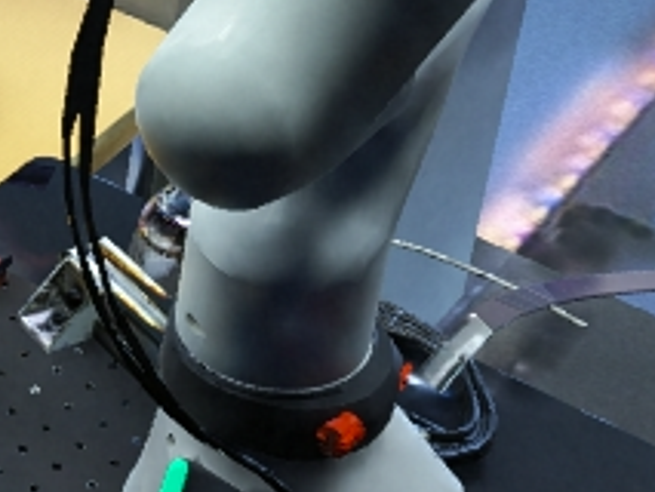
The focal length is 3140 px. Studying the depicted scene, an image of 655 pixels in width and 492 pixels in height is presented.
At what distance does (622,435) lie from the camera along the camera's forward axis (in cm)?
203.5

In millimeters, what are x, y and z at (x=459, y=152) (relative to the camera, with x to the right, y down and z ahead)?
(138, -98, 3276)

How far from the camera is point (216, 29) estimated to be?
152.8 cm

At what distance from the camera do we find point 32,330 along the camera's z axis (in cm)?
200.3

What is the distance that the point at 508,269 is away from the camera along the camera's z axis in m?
3.560

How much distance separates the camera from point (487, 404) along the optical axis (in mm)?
2010

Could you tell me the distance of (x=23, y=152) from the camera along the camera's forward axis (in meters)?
2.344

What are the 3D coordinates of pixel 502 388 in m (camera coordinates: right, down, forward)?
(0.114, 0.093, 2.054)

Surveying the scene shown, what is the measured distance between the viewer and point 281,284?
1657mm

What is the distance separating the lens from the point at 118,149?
2.420 meters

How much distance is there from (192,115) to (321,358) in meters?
0.218

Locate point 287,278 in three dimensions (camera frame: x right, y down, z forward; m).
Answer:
(-0.021, 0.017, 1.656)

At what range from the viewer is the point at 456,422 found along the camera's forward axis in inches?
79.51
